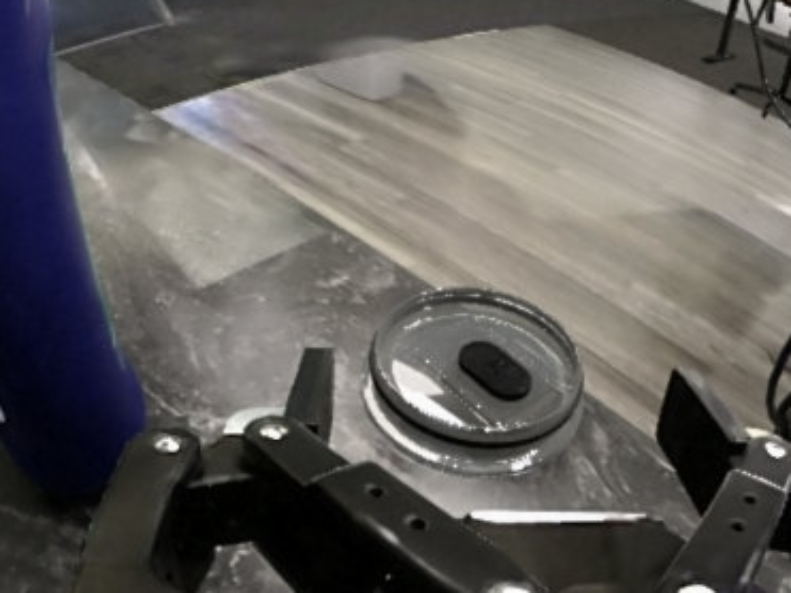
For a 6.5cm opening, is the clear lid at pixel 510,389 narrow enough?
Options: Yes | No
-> No
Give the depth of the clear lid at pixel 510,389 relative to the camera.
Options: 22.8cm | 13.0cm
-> 22.8cm
